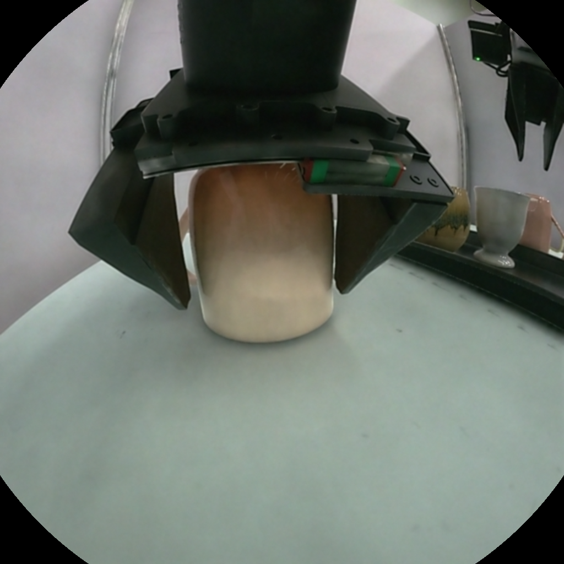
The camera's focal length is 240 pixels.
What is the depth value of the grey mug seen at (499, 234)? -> approx. 19.6 centimeters
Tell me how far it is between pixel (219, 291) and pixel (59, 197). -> approx. 43.7 centimeters
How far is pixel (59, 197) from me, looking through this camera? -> approx. 27.2 centimeters
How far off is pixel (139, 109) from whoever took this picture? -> approx. 8.2 centimeters
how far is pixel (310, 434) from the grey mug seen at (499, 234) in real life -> approx. 30.5 centimeters
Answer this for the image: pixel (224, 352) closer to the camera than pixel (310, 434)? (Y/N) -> N
